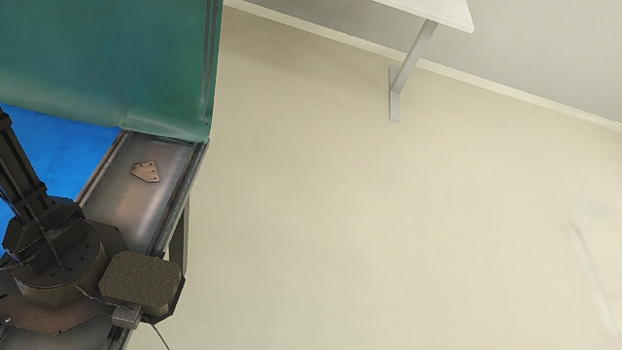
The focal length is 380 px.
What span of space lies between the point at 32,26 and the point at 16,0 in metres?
0.053

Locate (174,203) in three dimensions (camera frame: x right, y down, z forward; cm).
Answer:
(-28.7, 6.0, 80.9)

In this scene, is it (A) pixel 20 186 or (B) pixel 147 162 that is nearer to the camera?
(A) pixel 20 186

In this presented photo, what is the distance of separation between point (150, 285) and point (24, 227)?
0.679 feet

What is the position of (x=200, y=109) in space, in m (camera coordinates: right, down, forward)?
(-0.255, -0.152, 0.888)

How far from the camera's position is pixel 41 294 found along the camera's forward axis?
584mm

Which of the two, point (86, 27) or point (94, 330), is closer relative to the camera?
point (94, 330)

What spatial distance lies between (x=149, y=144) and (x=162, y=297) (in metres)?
0.418

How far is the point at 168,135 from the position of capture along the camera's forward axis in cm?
91.6

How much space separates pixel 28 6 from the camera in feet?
2.450

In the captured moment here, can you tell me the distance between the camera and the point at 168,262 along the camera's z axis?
67.4 centimetres

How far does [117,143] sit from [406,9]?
1505 mm

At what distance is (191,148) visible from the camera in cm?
94.1

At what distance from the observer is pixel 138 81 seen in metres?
0.849

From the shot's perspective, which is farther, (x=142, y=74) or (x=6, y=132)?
(x=142, y=74)

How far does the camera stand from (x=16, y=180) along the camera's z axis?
1.543 feet

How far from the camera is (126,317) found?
24.01 inches
